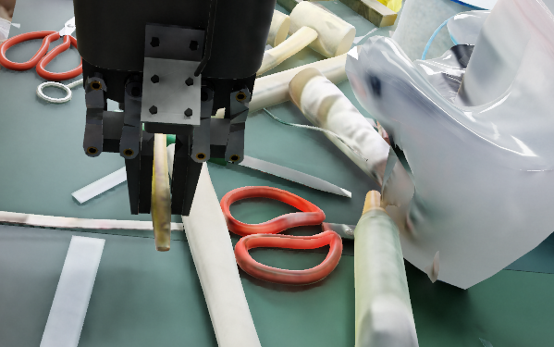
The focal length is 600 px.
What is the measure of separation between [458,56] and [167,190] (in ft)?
0.975

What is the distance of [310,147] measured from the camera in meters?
0.634

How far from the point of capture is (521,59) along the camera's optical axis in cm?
43.4

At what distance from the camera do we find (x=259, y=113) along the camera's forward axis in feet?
2.168

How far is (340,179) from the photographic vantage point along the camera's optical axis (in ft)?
1.974

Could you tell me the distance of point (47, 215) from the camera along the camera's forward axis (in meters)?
0.457

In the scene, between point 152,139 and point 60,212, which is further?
point 60,212

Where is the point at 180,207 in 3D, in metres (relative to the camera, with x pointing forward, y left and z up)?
(0.389, 0.062, -0.022)

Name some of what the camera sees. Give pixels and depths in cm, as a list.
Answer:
- cardboard tube (310, 89): 65.7 cm
- flat white bar (212, 234): 45.5 cm
- wide white strip (76, 307): 39.6 cm
- metal rod rack (366, 7): 98.5 cm
- red scissors (335, 236): 51.2 cm
- large white mallet (313, 20): 80.6 cm

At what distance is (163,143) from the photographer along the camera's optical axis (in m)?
0.448

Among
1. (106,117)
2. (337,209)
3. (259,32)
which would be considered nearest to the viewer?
(259,32)

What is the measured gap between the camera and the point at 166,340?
39.8 cm

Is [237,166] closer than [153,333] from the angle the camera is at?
No

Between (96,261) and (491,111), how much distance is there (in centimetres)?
30.1

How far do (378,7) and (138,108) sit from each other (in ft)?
2.463

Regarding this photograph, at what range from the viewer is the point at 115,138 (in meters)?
0.339

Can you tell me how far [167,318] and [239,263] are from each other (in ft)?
0.246

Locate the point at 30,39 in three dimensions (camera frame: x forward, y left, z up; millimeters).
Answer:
(646, 267, 145)
